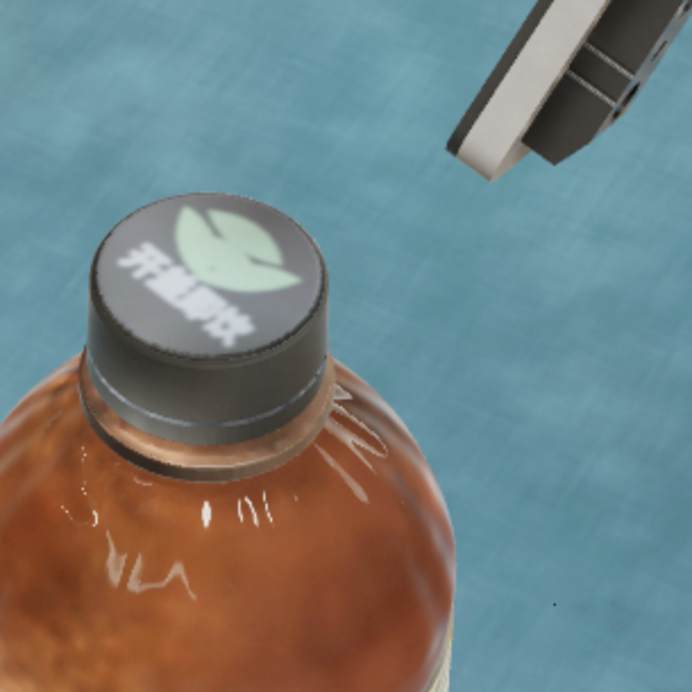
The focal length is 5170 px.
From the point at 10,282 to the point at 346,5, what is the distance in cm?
9.3

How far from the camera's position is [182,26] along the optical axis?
942 mm

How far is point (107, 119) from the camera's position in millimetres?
925

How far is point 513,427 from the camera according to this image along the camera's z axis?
87.7cm

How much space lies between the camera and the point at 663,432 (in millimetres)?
878

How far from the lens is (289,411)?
63.6 cm

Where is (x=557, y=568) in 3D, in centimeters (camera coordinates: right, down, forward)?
(3.5, 3.7, 85.6)

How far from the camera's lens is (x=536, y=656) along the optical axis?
843mm

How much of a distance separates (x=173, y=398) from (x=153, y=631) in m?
0.033

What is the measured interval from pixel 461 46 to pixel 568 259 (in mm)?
56

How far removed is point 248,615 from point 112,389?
0.034 metres

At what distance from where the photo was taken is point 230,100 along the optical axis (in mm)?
929

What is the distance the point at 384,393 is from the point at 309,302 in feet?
0.825

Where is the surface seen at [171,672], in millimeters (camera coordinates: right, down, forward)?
(-22, 41, 644)

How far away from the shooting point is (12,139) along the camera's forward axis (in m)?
0.920

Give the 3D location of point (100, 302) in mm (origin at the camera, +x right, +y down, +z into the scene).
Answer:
(-30, -5, 630)

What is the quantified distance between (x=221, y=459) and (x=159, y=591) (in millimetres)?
19

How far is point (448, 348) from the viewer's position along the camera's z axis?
88.9 cm
